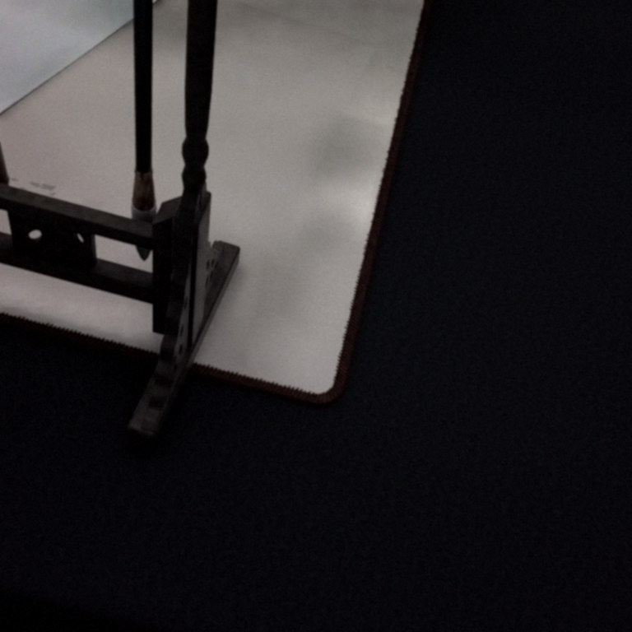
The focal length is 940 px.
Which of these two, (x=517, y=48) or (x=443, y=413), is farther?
(x=517, y=48)

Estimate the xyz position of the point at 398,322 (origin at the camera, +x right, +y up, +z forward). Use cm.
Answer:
(5.3, -0.4, 60.5)

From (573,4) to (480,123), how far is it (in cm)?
19.4

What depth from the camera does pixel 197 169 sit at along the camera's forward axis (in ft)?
1.446

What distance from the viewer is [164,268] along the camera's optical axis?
0.500m

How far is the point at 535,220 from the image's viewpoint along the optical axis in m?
0.673

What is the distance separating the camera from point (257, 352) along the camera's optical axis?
0.573 metres

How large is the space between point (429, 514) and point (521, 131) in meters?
0.335

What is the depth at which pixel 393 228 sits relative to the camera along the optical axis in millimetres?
650

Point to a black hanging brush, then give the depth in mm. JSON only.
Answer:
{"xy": [144, 8], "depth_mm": 392}

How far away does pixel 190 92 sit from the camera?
1.322 feet

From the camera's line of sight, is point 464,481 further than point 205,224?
Yes

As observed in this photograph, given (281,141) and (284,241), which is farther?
(281,141)

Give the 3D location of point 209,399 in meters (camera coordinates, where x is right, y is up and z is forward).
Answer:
(-0.063, -0.049, 0.554)

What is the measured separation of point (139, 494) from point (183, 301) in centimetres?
11.0

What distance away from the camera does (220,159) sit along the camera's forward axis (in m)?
0.662

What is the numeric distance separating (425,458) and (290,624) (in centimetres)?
12.7

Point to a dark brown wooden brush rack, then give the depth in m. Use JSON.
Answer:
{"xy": [178, 270], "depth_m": 0.484}

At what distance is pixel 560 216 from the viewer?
2.226 feet
